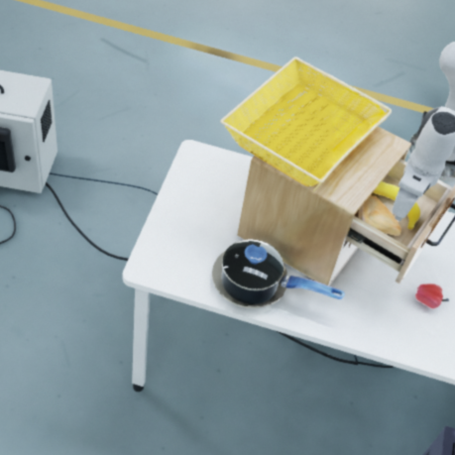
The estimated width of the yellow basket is 0.31 m.
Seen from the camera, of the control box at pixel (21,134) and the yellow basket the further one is the control box.
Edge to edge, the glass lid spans 0.17 m.
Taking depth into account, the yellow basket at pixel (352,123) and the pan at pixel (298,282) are 0.47 m apart.
